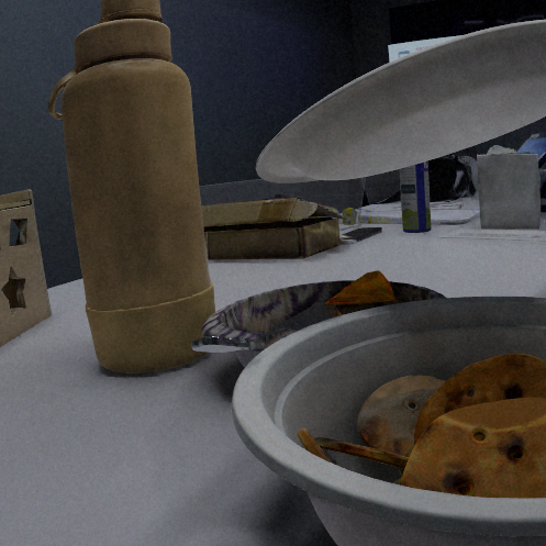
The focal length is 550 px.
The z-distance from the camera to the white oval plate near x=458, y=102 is 22 centimetres.
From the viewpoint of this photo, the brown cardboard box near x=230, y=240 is 82 centimetres away.
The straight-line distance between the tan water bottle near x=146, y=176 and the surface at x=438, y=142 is 18 centimetres.
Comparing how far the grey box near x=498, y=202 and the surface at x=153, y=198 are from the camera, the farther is the grey box near x=498, y=202.
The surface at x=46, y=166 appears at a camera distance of 188 centimetres.
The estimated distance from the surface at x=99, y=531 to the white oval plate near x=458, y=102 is 23 centimetres.
